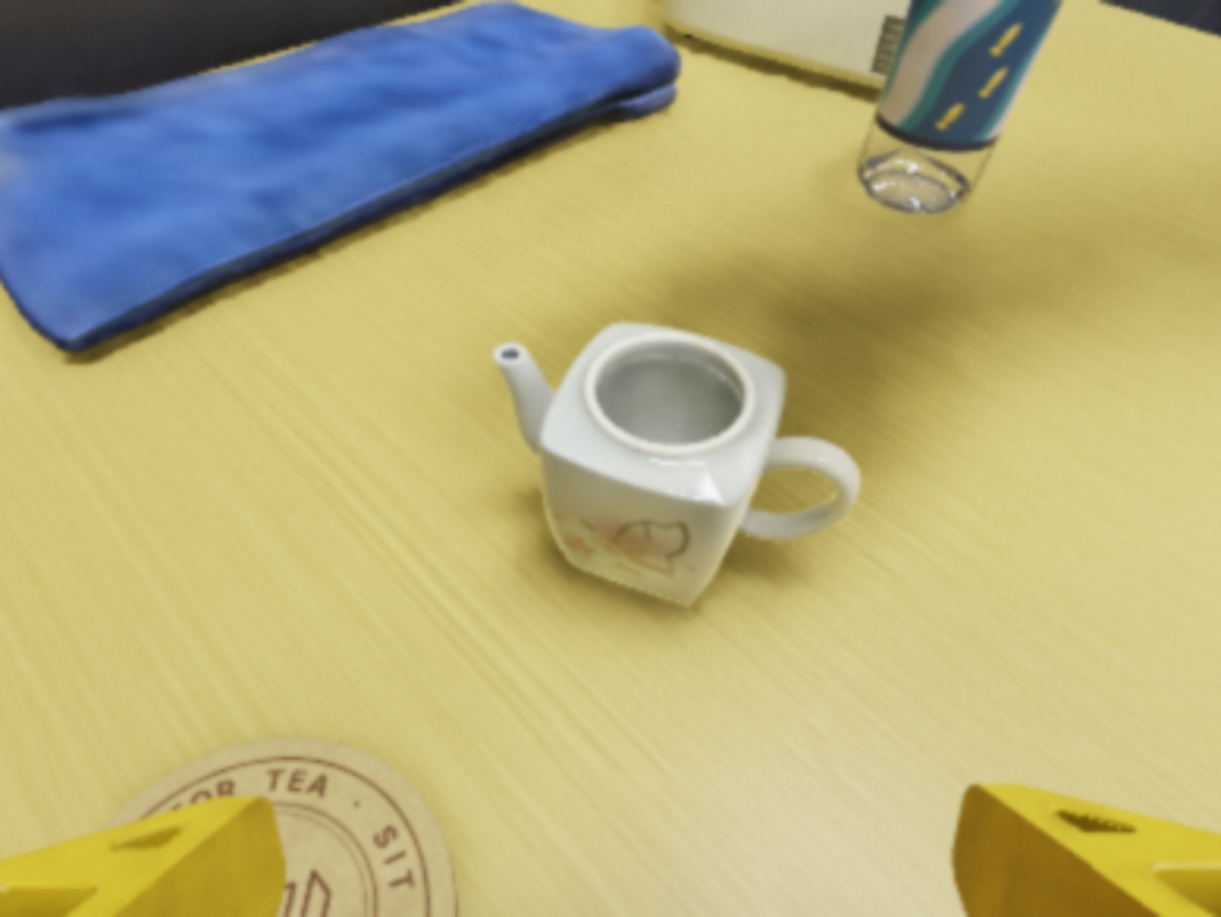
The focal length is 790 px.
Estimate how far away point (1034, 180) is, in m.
0.440
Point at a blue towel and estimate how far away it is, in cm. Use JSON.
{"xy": [76, 215], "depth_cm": 35.4}
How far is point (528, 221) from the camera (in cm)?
39.8
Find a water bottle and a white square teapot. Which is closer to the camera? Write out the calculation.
Water bottle: pixel (946, 146), depth: about 37.6 cm
White square teapot: pixel (619, 434), depth: about 20.1 cm
Depths: 20.1 < 37.6
Closer: white square teapot
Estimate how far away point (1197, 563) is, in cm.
26.8
